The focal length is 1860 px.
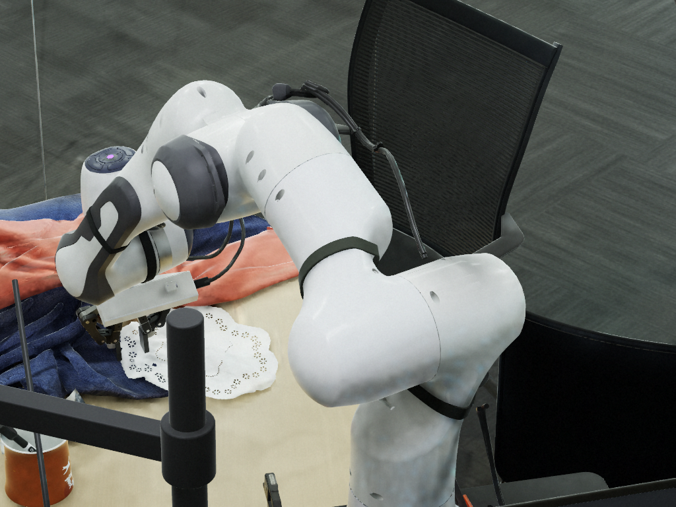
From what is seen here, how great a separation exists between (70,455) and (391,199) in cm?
116.0

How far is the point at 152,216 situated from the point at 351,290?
487mm

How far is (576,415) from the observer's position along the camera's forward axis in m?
2.745

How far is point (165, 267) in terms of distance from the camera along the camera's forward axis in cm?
238.9

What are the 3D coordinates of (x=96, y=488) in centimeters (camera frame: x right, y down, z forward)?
(-31.7, 30.9, 244.5)

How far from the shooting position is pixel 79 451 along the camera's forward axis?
8.241ft

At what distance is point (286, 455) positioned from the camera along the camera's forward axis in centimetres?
251.3

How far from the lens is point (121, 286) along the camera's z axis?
7.740ft

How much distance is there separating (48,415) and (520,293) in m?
0.578

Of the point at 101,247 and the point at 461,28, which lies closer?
the point at 101,247

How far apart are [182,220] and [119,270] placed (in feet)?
1.179

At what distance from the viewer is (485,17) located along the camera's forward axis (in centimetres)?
325.8

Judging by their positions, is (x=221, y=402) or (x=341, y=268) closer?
(x=341, y=268)

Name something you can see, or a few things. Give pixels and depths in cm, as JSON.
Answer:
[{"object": "white scalloped paper placemat", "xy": [243, 360], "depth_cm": 268.8}]

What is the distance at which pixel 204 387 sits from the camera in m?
1.386

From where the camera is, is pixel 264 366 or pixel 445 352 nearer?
pixel 445 352

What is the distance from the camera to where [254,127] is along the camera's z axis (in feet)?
6.319

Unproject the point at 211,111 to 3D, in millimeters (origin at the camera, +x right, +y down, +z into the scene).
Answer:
(-141, -159, 2080)
